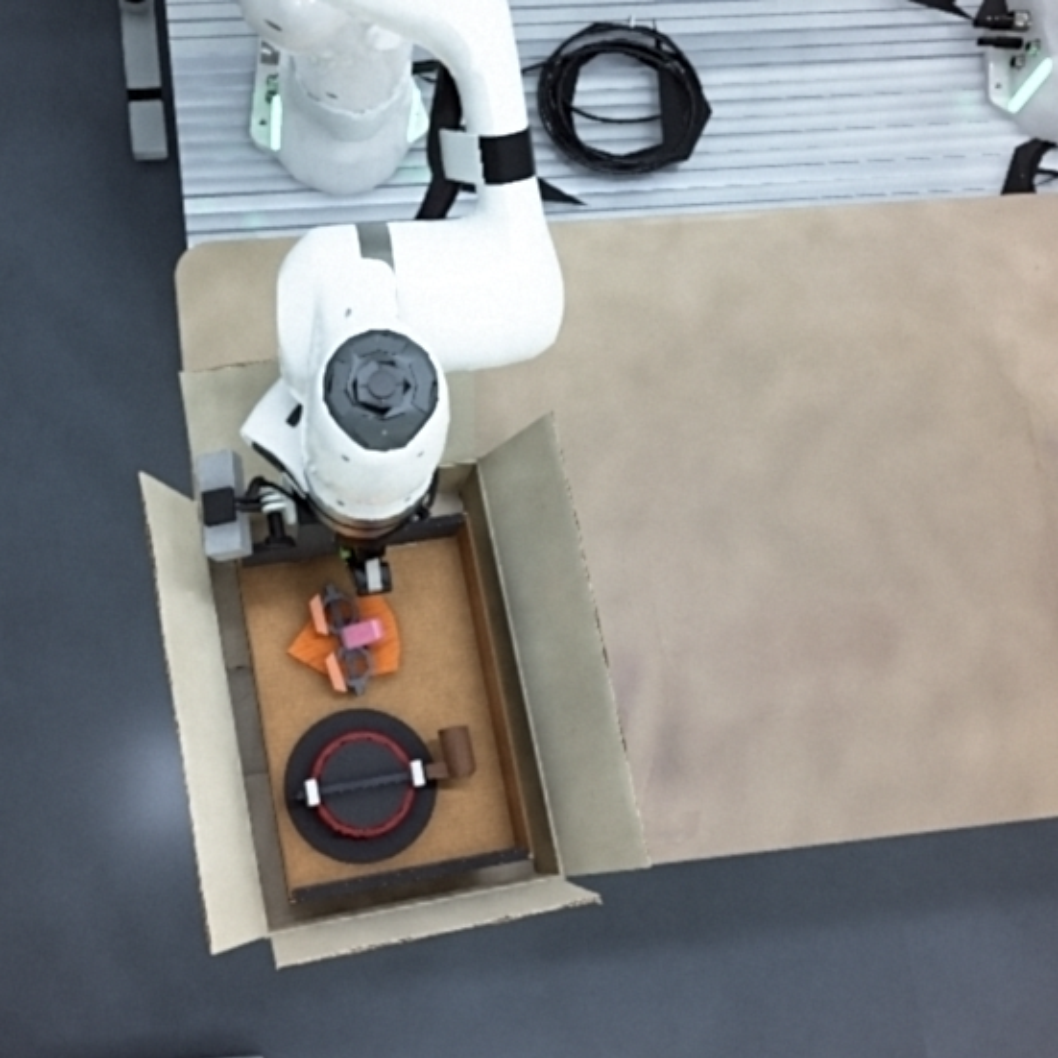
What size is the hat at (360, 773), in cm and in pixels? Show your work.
Real size ≈ 12.2 cm
Edges: (360, 709), (360, 863)
Size in the image = 863 - 709 = 154 px
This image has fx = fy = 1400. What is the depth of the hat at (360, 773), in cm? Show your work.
Depth = focal length × real size / size in the image = 1400 × 12.2 / 154 = 110.9 cm
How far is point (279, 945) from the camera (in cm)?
102.5
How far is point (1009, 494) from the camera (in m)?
1.328
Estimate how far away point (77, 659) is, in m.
2.097
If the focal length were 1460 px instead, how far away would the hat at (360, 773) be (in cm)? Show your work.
Depth = focal length × real size / size in the image = 1460 × 12.2 / 154 = 115.7 cm
